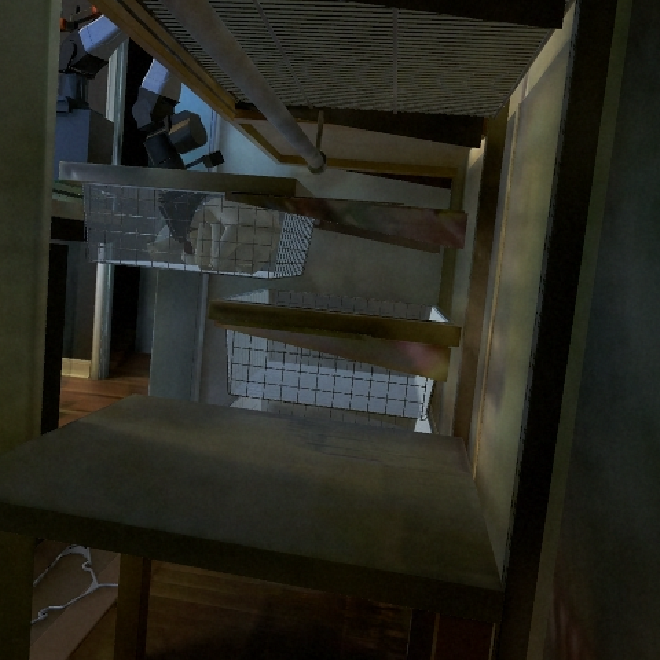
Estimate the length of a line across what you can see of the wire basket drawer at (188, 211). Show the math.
Real size: about 19.0 cm
Endpoints: (184, 270), (191, 170)
Size in pixels = sqrt((191 - 184)^2 + (270 - 170)^2) = 100 px
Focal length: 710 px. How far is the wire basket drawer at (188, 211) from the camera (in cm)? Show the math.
Depth = focal length * real size / size in pixels = 710 * 19.0 / 100 = 134.9 cm
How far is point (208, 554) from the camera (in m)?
0.66
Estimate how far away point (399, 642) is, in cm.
145.6
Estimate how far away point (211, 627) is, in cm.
145.2
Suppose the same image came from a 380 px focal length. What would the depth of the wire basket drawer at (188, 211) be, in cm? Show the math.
Depth = focal length * real size / size in pixels = 380 * 19.0 / 100 = 72.2 cm
